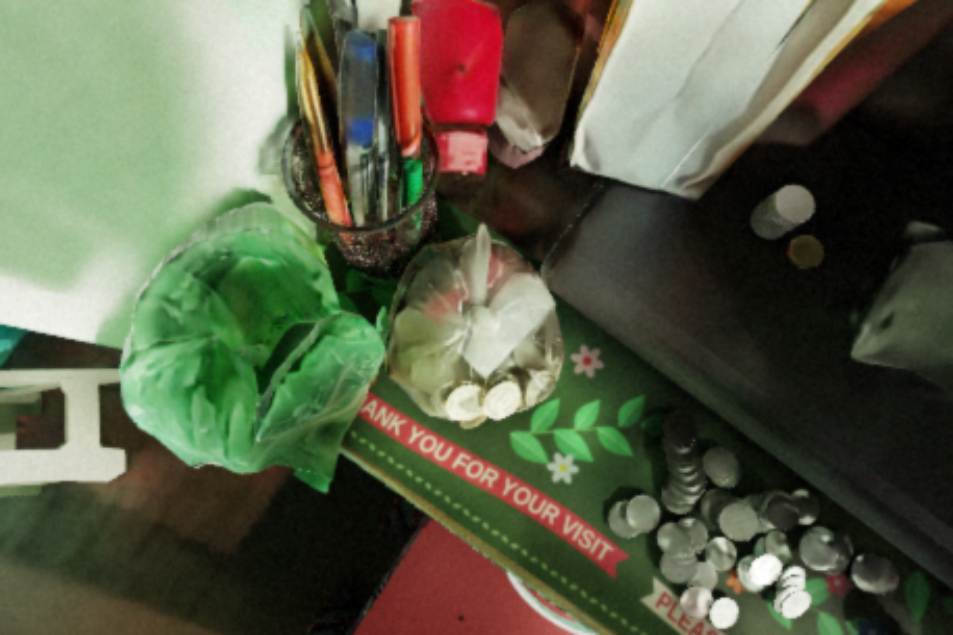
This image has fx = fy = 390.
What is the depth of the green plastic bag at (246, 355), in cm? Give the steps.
Physical size ~ 12.9 cm
Opposite edges: (200, 466), (301, 229)
Size in the image = sqrt((301 - 200)**2 + (466 - 229)**2) = 258 px
Depth = focal length * physical size / size in the image = 390 * 12.9 / 258 = 19.5 cm
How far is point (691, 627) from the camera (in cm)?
26.4
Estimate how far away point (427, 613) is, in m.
0.843
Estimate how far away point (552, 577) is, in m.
0.267
